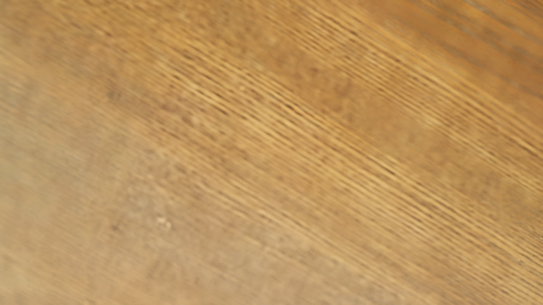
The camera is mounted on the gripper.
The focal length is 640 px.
1. Report the depth value at point [143, 46]. Tell me briefly.
Maybe 26.4 cm.
2. Using depth, how far is point [425, 188] from point [446, 16]? Tell me briefly.
Around 7.4 cm.
3. Looking at this photo, what's the depth of point [421, 61]? Tell me briefly.
That's 27.2 cm.
4. How far does point [143, 287] lie from the point of view of this shot? Tell me briefly.
I'd say 27.2 cm.
